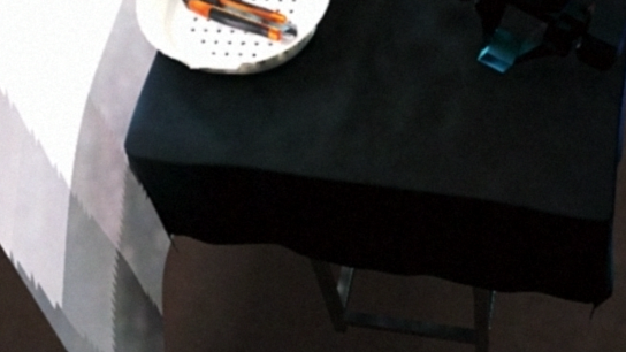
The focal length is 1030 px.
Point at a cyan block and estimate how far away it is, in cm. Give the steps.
Position in the image: (503, 53)
Endpoints: (492, 66), (509, 33)
Apparent span = √((509 − 492)² + (66 − 33)²) = 37 px
Physical span ≈ 3.9 cm
Depth = focal length × physical span / apparent span = 1030 × 3.9 / 37 = 108.6 cm
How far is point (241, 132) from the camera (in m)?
1.114
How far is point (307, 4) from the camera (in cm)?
118.3
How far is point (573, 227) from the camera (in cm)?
101.2
